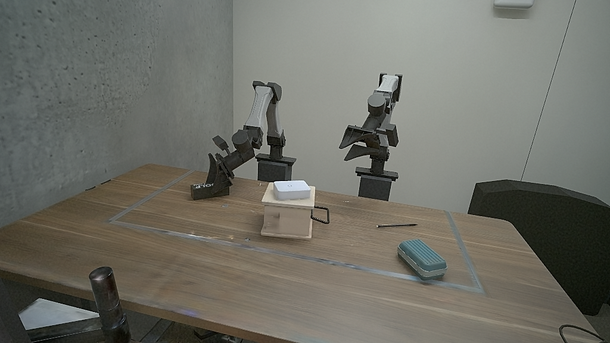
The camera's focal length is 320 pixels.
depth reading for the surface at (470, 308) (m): 0.728
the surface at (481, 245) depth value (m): 0.993
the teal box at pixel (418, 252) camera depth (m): 0.836
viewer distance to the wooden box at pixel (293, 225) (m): 0.934
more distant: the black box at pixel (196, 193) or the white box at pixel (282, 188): black box
